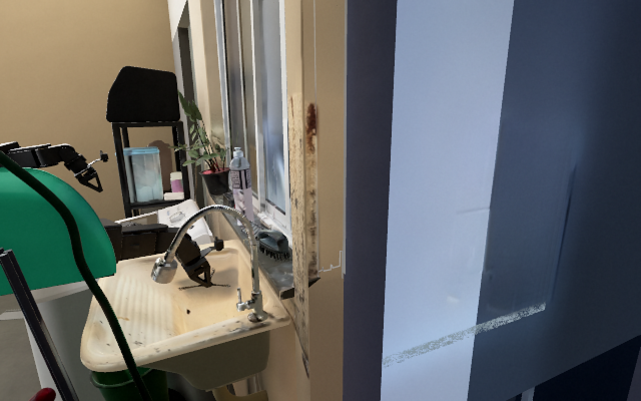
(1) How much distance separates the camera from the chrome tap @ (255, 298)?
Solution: 81.6 centimetres
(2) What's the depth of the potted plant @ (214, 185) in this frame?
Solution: 160.2 centimetres
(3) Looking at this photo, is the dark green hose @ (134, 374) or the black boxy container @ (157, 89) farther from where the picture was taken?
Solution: the black boxy container
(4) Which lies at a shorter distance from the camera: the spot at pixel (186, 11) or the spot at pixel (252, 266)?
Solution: the spot at pixel (252, 266)
